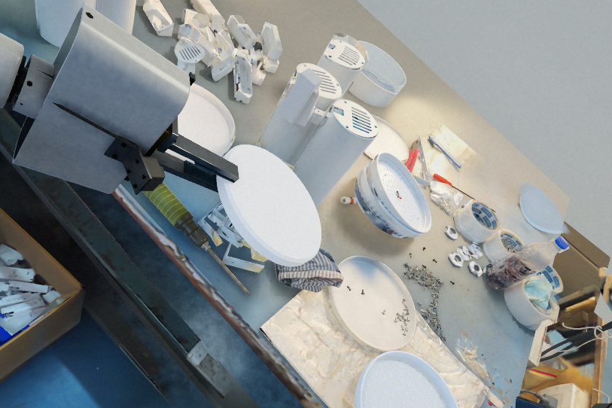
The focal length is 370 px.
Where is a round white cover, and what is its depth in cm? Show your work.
Location: (281, 227)
Edge pixels: (229, 150), (308, 261)
Size in the image = sqrt((308 - 229)^2 + (261 - 150)^2) = 136 px
True size ≈ 16.3 cm
Depth = focal length * true size / size in the image = 370 * 16.3 / 136 = 44.3 cm
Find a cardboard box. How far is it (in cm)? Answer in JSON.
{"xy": [25, 295], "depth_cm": 105.0}
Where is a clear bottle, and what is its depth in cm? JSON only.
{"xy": [532, 261], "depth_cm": 72.6}
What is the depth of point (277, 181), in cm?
48.9
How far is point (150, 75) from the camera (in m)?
0.286
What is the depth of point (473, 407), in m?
0.603
